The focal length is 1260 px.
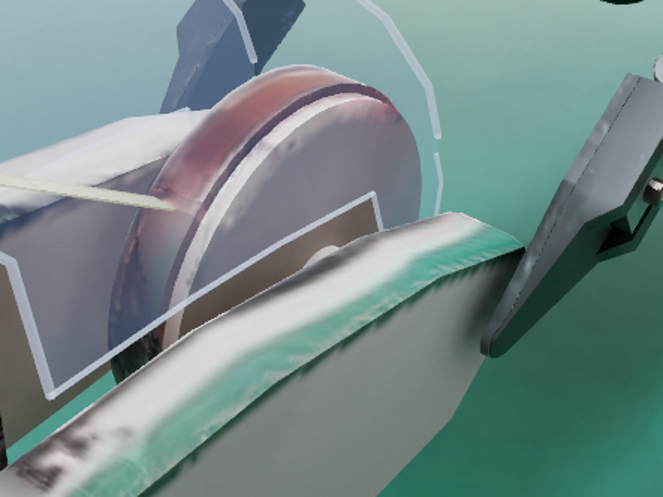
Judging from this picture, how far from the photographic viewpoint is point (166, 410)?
0.183 meters

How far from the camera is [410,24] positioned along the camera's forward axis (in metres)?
0.518

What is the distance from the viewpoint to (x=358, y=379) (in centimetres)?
21.4

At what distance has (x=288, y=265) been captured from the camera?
24.9 centimetres

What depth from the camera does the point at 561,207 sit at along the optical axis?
0.238 metres

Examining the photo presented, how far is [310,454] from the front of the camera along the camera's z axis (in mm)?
211
